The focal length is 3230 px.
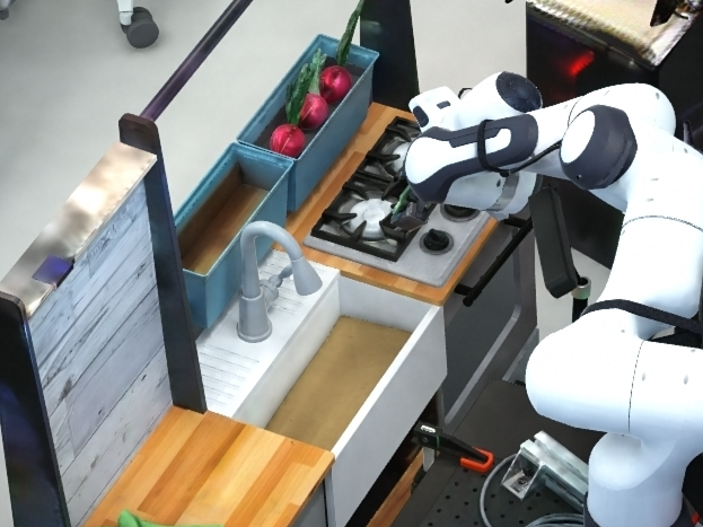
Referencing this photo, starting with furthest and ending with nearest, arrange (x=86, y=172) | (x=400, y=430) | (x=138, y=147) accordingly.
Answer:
(x=86, y=172), (x=400, y=430), (x=138, y=147)

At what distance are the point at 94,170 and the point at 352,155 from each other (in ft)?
2.561

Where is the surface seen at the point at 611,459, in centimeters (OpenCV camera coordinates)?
(30.0, 22.7, 373.1)

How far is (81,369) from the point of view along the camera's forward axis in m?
4.146

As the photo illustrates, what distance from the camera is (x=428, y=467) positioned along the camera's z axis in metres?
4.167

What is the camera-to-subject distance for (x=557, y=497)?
4069 millimetres

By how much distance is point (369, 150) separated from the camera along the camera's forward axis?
473.7cm

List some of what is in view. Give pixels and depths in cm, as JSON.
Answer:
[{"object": "toy faucet", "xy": [301, 281], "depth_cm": 437.3}, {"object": "white chair", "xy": [139, 26], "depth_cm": 584.5}, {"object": "radish", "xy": [340, 78], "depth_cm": 466.8}]

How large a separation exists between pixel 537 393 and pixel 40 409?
2.228ft

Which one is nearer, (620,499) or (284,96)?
(620,499)

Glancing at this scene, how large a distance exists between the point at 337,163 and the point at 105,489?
71.8 cm

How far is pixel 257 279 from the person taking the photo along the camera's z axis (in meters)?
4.447

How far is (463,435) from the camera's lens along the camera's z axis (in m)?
4.173

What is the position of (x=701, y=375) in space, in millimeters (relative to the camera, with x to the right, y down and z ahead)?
(392, 125, 3616)

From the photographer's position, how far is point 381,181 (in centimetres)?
470.6

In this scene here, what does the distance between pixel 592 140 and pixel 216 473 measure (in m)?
0.816

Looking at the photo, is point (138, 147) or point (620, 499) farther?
point (138, 147)

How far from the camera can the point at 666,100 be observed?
12.941 feet
